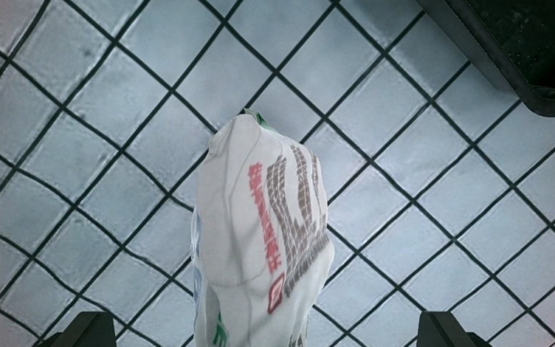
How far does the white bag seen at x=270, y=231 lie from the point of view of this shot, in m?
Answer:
That's 0.084 m.
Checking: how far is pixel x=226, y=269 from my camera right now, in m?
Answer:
I'd say 0.071 m.
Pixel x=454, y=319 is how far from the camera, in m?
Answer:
Roughly 0.093 m.
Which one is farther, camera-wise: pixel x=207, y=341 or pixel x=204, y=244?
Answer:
That would be pixel x=207, y=341.
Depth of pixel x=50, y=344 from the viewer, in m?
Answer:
Maybe 0.090 m.
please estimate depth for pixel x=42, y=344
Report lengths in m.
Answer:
I'd estimate 0.090 m.
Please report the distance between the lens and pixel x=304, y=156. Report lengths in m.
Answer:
0.114 m or so.
